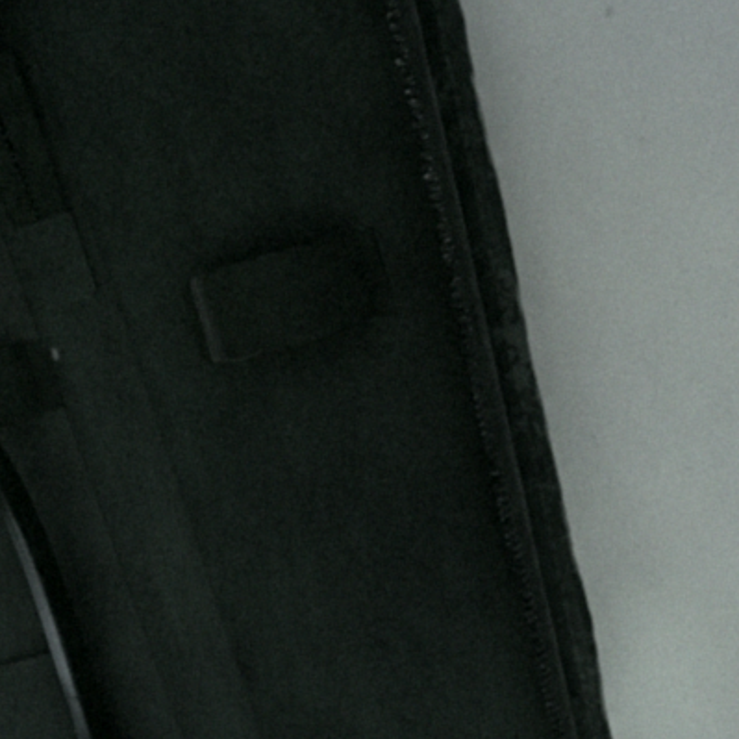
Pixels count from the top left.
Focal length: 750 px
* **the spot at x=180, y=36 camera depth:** 146 mm
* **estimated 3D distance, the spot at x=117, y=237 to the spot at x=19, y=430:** 52 mm
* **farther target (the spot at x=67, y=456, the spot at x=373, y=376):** The spot at x=67, y=456
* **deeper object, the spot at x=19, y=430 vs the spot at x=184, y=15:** The spot at x=19, y=430
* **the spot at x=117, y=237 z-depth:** 163 mm
